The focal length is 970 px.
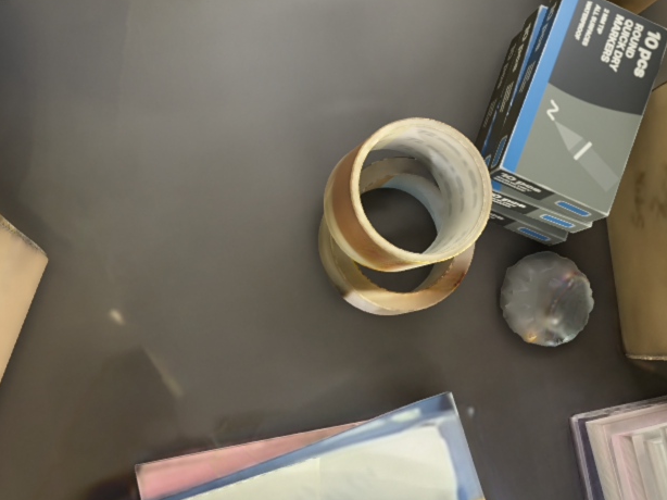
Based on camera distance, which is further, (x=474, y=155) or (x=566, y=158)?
(x=566, y=158)

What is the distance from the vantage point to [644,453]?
1.947ft

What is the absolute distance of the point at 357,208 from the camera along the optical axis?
1.838 feet

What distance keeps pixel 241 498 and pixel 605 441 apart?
23.8cm

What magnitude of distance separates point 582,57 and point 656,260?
5.61 inches

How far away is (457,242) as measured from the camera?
0.58 metres

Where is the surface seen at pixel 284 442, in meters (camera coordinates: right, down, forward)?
(-0.033, 0.128, 0.644)

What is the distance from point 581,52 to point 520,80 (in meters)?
0.04

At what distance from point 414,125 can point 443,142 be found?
0.03 meters

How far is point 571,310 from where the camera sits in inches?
26.65

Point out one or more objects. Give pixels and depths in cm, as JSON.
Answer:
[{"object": "tape roll", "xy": [441, 276], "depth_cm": 64.2}, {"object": "translucent round disc", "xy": [551, 282], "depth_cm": 67.9}]

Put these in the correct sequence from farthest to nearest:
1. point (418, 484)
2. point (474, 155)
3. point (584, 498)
1. point (584, 498)
2. point (418, 484)
3. point (474, 155)

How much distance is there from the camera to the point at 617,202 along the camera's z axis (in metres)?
0.70

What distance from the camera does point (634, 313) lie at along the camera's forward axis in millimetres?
684

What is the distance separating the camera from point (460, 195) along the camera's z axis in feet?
2.02

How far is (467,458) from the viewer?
0.62 m

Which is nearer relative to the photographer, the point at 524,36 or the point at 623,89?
the point at 623,89

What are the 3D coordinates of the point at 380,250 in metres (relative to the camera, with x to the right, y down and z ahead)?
(0.028, 0.000, 0.568)
